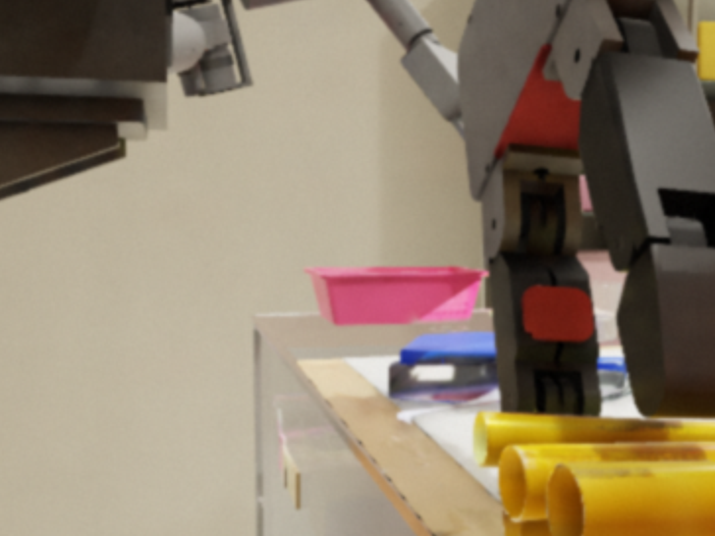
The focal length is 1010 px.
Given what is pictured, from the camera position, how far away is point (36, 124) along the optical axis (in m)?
0.66

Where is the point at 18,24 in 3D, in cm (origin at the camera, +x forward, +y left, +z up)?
(56.5, 17.8, 12.9)

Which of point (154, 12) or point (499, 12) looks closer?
point (499, 12)

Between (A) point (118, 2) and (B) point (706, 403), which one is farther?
(A) point (118, 2)

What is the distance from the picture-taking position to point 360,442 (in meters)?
0.69

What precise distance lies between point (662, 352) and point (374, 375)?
2.171 ft

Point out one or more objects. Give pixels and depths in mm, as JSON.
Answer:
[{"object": "blue price label gun", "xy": [464, 362], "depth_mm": 809}, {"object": "pink plastic basket", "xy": [439, 291], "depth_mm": 1501}]

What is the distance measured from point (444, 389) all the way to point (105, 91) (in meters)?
0.35

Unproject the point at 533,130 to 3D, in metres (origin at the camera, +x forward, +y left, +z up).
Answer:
(0.483, -0.085, 0.066)

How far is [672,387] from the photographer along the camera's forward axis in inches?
12.30

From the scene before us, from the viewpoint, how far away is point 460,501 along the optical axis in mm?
538

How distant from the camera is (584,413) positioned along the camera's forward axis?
1.495ft

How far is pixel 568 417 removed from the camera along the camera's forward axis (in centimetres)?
37.9

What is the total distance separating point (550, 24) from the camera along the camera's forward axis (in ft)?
1.43

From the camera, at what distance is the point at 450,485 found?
570 mm

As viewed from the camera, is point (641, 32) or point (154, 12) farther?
point (154, 12)

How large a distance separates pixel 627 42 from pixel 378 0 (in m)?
1.12

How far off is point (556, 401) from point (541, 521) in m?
0.10
